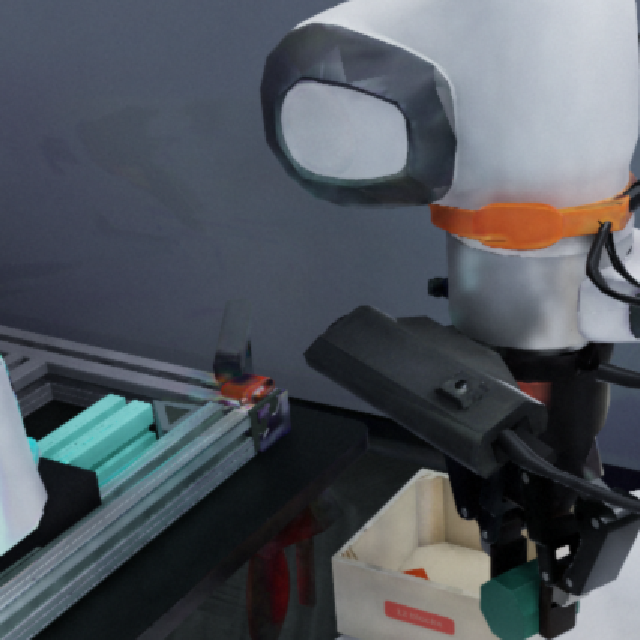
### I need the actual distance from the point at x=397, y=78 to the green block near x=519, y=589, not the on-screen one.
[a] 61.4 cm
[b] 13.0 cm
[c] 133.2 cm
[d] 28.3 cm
d

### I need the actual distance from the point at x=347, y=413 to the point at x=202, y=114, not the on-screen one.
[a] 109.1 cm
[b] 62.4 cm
b

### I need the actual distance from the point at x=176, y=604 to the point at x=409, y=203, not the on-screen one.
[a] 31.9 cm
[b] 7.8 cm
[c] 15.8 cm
a

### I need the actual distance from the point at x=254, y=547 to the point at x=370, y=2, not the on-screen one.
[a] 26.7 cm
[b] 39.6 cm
b

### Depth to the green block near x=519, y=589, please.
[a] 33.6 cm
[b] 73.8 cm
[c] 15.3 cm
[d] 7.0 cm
b

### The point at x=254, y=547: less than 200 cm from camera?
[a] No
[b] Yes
b

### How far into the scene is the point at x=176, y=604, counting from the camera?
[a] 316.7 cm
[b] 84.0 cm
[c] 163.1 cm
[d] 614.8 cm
b

